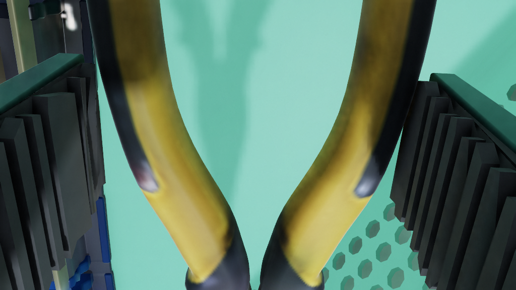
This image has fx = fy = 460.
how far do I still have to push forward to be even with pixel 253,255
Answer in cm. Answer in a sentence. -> The axial distance from the jaws to pixel 253,255 is 10 cm.
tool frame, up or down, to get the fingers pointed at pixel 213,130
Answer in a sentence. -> For pointing at pixel 213,130, the required vertical shift in the gripper's frame is down.
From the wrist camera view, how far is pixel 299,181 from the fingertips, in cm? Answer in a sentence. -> The gap between the jaw tips and pixel 299,181 is about 12 cm.
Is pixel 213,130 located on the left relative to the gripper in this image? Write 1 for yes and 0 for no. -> 1
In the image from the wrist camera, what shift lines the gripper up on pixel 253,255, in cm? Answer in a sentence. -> The end effector points straight at pixel 253,255 after shifting 0 cm left and 10 cm down.
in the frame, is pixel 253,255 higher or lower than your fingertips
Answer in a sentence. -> Pixel 253,255 is lower in the frame.
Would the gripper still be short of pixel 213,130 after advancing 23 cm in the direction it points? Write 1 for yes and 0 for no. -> 0
